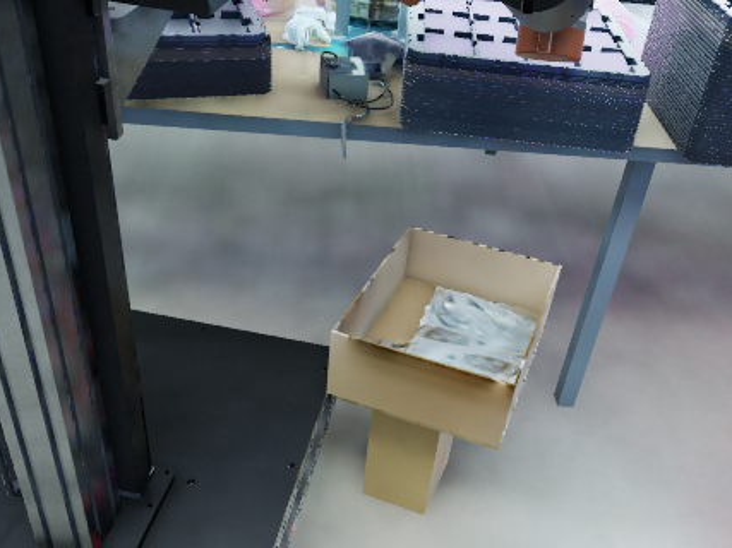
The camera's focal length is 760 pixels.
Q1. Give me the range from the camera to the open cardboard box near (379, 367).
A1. 119.9cm.

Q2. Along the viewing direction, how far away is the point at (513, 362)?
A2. About 132.6cm from the camera.

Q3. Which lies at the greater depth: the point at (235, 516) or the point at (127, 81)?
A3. The point at (235, 516), by depth.

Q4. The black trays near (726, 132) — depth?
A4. I'd estimate 118.7cm.

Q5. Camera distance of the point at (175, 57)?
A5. About 121.6cm.

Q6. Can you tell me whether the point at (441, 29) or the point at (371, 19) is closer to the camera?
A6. Closer: the point at (441, 29)

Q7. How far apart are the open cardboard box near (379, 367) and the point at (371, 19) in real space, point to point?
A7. About 77.9cm.

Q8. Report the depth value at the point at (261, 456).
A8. 118.3cm from the camera.

